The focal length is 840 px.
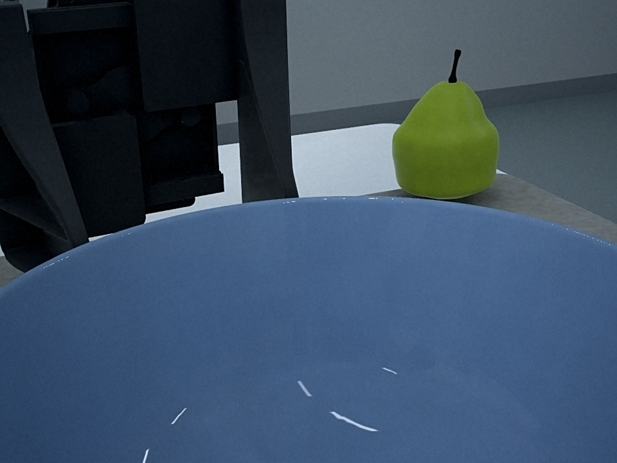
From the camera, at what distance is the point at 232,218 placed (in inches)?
11.79

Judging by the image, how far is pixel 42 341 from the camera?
0.823ft

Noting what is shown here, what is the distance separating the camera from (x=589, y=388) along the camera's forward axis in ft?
0.85

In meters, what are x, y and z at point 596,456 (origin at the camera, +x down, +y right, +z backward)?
(0.067, 0.085, -0.249)

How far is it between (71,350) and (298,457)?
8.5cm

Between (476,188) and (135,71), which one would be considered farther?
(476,188)

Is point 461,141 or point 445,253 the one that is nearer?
point 445,253

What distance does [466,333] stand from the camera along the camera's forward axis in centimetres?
29.4

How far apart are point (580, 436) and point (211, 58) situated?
0.21 metres

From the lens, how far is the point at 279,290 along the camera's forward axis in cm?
30.6

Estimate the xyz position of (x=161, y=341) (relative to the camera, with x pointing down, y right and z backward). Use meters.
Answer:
(0.038, -0.050, -0.288)

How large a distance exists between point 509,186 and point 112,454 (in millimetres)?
378

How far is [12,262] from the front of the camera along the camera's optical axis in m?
0.33

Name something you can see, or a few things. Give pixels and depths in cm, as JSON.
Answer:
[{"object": "green pear", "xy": [464, 159], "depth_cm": 51.3}]

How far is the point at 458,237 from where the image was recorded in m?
0.29

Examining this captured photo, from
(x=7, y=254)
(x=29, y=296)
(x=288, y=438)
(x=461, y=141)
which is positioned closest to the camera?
(x=29, y=296)

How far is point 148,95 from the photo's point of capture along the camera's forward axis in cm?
34.8

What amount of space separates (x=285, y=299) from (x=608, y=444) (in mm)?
120
